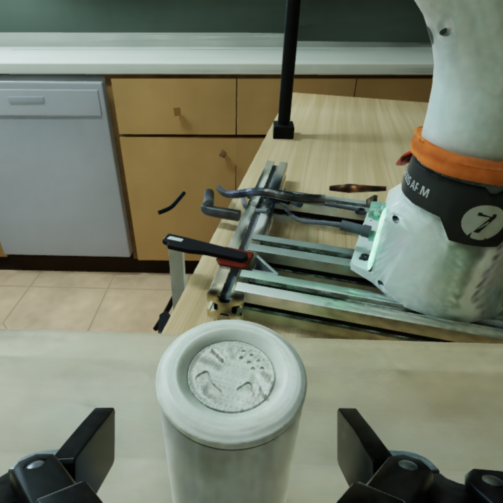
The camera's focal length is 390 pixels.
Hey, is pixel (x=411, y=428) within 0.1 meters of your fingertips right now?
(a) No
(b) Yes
(a) No
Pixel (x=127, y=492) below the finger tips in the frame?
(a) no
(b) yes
(b) yes
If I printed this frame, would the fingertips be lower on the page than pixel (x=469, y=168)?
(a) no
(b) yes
(b) yes
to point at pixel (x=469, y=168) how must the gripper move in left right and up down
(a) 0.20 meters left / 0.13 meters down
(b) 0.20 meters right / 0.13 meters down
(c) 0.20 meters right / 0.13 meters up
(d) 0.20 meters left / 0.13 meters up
(c) 0.20 meters right / 0.13 meters up
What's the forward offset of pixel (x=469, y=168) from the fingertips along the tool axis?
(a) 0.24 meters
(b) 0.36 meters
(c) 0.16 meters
(c) 0.16 meters
